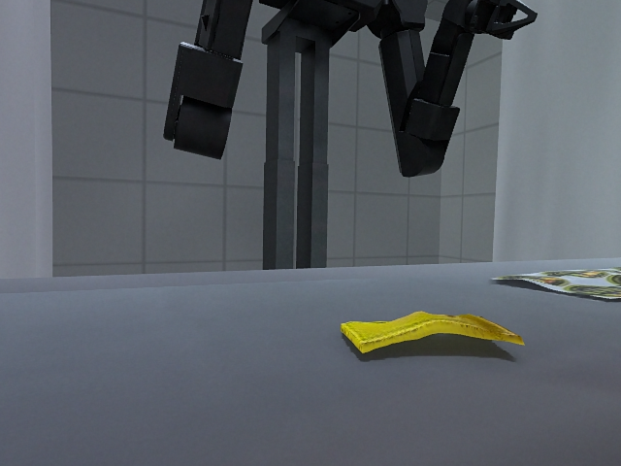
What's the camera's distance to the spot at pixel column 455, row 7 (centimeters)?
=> The spot at pixel column 455, row 7 sits about 85.4 cm away.
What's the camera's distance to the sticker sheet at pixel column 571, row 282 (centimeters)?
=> The sticker sheet at pixel column 571, row 282 sits about 30.1 cm away.
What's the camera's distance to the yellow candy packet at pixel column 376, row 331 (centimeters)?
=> The yellow candy packet at pixel column 376, row 331 sits about 14.2 cm away.
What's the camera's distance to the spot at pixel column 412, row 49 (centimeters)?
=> The spot at pixel column 412, row 49 sits about 95.7 cm away.
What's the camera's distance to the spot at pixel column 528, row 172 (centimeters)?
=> The spot at pixel column 528, row 172 sits about 99.0 cm away.
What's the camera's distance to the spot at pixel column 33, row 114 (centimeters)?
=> The spot at pixel column 33, row 114 sits about 48.9 cm away.
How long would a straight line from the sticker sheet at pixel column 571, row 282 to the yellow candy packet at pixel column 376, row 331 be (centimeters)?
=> Around 23.2 cm.
